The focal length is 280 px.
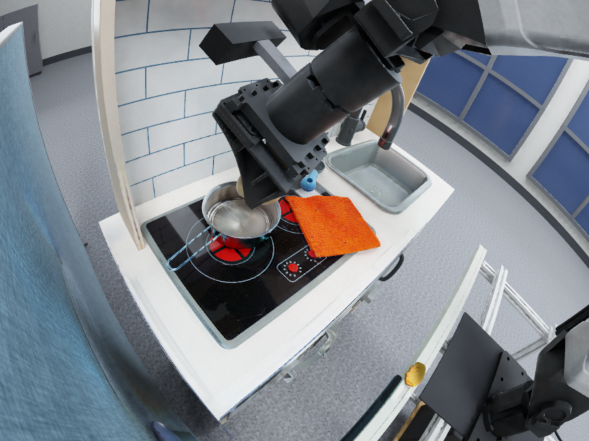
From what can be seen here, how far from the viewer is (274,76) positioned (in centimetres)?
36.8

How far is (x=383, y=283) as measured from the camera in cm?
117.4

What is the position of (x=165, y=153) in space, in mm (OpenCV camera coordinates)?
(-165, -87, 325)

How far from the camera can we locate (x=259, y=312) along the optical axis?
281 mm

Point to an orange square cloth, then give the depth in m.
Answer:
[344,236], 0.381 m

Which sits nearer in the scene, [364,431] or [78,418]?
[78,418]

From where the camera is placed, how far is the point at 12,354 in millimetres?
74

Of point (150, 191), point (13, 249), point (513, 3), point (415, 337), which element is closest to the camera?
point (513, 3)

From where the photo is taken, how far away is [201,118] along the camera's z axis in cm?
33.1

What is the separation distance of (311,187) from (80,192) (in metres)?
1.282

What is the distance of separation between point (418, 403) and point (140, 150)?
1024mm

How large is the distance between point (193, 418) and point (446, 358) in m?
0.736

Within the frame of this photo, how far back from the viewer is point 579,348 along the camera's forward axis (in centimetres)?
13.2

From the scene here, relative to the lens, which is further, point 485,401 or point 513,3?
point 485,401

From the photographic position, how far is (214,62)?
195 mm

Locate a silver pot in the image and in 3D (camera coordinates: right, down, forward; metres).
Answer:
(218, 207), at (-0.101, -0.017, 0.365)

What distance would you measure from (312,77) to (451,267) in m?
1.480

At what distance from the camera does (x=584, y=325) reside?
140 millimetres

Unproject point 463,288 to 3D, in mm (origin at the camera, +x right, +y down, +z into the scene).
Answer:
(266, 104, 376)
